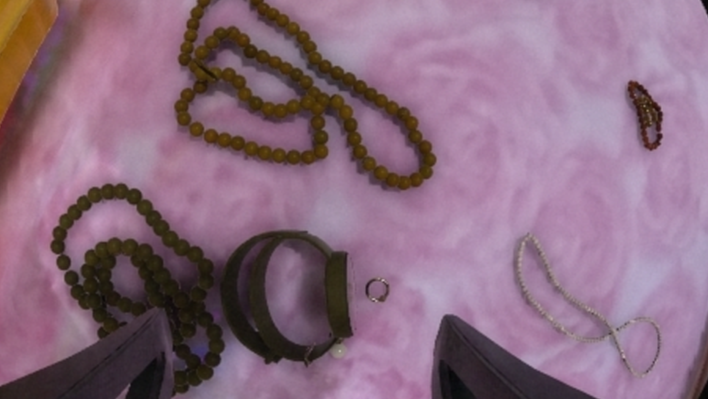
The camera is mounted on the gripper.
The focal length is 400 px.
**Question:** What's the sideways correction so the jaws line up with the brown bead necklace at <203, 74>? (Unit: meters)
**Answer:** left 0.049

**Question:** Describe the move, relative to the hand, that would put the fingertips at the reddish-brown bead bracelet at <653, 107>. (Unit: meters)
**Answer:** right 0.253, up 0.045 and forward 0.139

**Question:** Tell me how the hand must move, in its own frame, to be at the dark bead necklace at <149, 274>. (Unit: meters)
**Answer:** left 0.076, down 0.036 and forward 0.074

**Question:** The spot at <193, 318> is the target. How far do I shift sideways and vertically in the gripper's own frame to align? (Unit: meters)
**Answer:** left 0.054 and down 0.056

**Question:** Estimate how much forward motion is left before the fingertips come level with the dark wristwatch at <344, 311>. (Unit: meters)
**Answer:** 0.046

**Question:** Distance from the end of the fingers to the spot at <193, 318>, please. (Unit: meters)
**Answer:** 0.101

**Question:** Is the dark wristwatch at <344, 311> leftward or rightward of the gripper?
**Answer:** right

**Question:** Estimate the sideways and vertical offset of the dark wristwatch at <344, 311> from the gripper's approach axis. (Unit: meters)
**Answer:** right 0.017 and down 0.032

